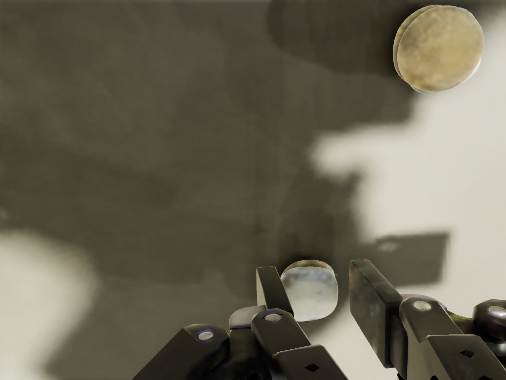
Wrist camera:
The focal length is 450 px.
### Which way should the end effector shift to line up with the point at <266, 224>, left or right?
The point at <266, 224> lies to the gripper's left.

### the point at <142, 247> less than 0.1 m from the end effector fingertips
Yes.

### For alignment with the point at <363, 343>, is a left correction of the hand required?
No.

### For alignment with the point at <363, 343>, how much vertical motion in the tool frame does the gripper need, in m? Round it.
Viewed through the wrist-mounted camera, the point at <363, 343> is displaced vertically from the gripper's boresight by 0.04 m down.

